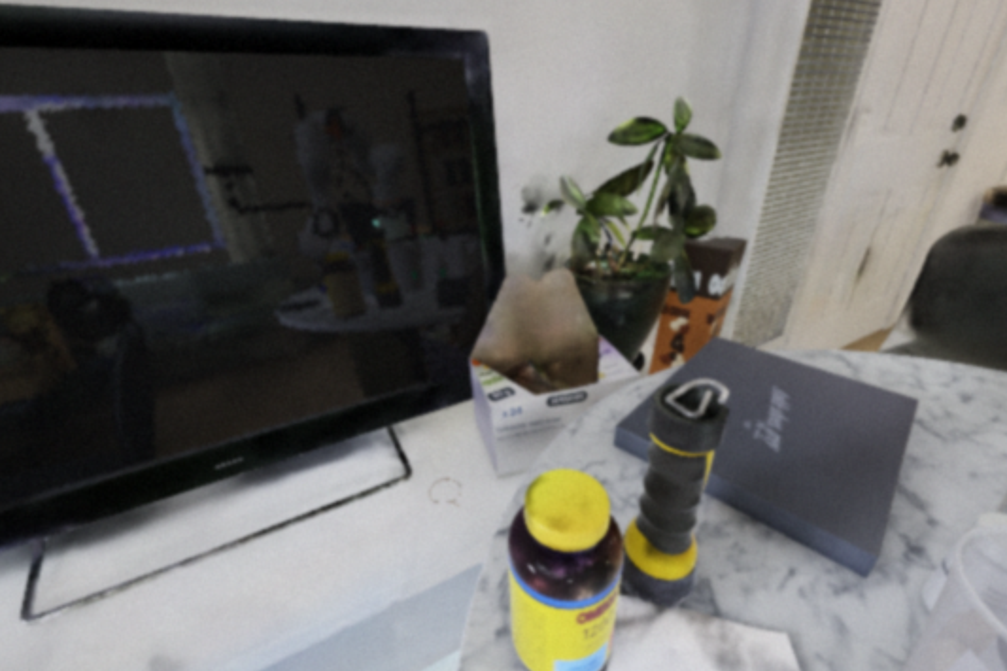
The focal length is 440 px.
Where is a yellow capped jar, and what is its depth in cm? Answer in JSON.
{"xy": [577, 632], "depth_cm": 29.4}
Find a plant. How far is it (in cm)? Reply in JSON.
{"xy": [637, 299], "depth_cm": 78.1}
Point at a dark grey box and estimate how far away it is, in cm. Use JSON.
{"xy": [807, 426], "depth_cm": 54.4}
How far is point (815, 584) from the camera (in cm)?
39.9
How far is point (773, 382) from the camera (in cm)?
62.4
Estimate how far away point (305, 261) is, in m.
0.62
